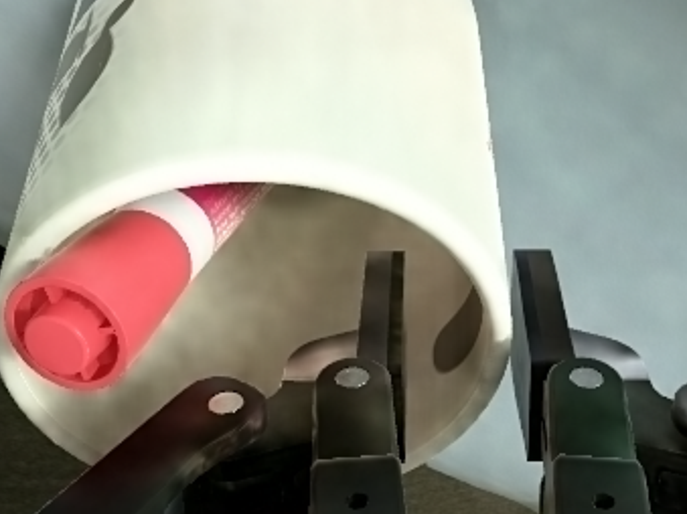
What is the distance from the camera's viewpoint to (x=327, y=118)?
14.8cm

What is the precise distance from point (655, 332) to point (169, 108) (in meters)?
0.20

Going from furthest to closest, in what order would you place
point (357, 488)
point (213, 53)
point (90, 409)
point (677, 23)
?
point (677, 23), point (90, 409), point (213, 53), point (357, 488)

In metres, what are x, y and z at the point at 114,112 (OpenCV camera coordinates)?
(-0.036, -0.023, 0.155)

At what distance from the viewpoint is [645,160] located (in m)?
0.26

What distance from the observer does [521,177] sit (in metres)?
0.27

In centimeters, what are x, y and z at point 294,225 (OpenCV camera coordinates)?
(-1.3, -0.9, 26.0)

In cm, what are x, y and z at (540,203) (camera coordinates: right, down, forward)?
(5.7, -1.5, 27.4)

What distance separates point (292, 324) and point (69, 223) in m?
0.09

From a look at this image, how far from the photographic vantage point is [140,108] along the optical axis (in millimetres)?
153

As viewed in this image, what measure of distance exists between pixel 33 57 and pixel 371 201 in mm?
136

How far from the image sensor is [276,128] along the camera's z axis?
144mm

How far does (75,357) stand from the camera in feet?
0.46

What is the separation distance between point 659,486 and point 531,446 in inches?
0.90

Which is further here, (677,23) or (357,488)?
(677,23)

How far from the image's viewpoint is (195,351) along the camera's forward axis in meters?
0.22

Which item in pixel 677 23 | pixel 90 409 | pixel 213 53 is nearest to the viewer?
pixel 213 53

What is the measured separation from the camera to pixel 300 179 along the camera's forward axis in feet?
0.46

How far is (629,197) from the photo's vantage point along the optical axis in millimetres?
271

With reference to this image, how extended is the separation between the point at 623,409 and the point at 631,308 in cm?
16.1
